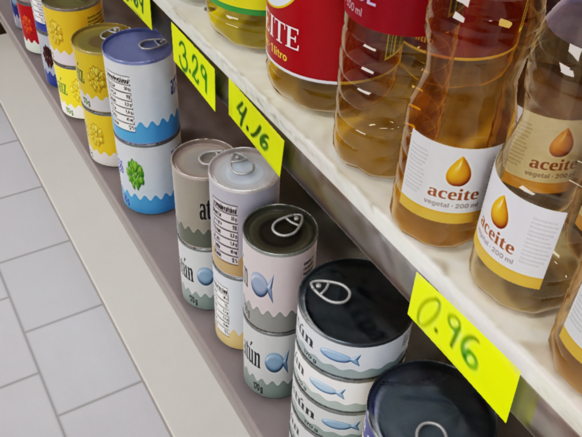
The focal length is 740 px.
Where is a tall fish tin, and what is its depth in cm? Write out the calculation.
Pixel: (285, 260)
Edge pixels: (280, 203), (280, 333)
Apparent size = 333 − 203 = 130 px
True size ≈ 10.8 cm
Depth = focal length × true size / apparent size = 740 × 10.8 / 130 = 61.5 cm
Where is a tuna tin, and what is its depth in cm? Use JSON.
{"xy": [310, 375], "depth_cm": 53.2}
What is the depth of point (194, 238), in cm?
69.7
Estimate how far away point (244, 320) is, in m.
0.641
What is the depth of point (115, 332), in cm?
133.5
